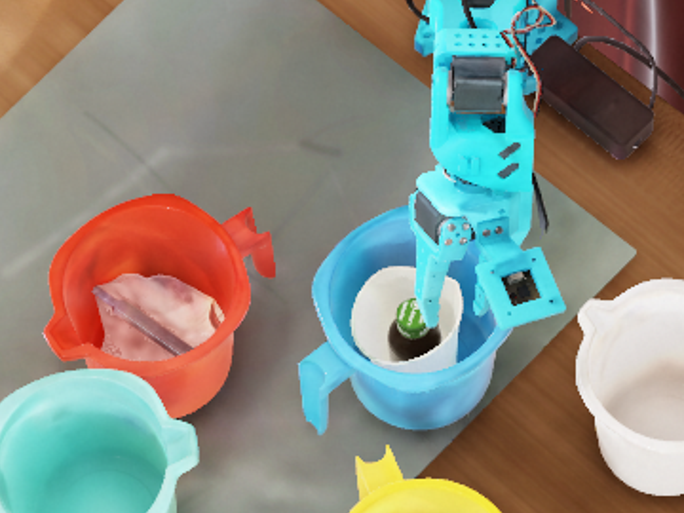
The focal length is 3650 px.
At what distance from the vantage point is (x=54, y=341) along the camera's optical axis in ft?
7.713

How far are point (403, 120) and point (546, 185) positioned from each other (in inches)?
4.38

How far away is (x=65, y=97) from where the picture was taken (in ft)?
8.412

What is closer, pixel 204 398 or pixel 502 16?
pixel 502 16

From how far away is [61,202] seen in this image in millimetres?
2527

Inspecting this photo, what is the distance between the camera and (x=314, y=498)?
2.420 meters

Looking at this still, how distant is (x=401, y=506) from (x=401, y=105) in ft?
1.162

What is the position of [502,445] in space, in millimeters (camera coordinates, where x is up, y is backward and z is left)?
(-126, -2433, -107)

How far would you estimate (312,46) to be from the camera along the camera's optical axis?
257.3 cm

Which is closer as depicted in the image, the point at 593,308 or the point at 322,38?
the point at 593,308

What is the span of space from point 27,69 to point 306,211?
0.758 feet

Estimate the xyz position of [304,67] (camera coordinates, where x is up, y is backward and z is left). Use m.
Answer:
(0.133, -2.566, 0.026)

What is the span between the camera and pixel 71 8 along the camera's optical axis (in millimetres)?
2599

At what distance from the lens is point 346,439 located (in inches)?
95.96

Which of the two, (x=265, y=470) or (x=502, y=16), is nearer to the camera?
(x=502, y=16)

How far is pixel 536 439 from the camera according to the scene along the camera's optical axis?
243.4 cm

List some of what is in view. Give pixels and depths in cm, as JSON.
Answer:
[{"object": "white mug shaped bin", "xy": [660, 388], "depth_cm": 244.3}, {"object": "teal mug shaped bin", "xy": [113, 477], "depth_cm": 242.8}, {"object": "red mug shaped bin", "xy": [113, 234], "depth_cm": 240.8}, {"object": "power supply brick", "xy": [620, 111], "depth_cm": 250.7}]

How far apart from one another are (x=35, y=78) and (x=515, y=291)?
0.503 meters
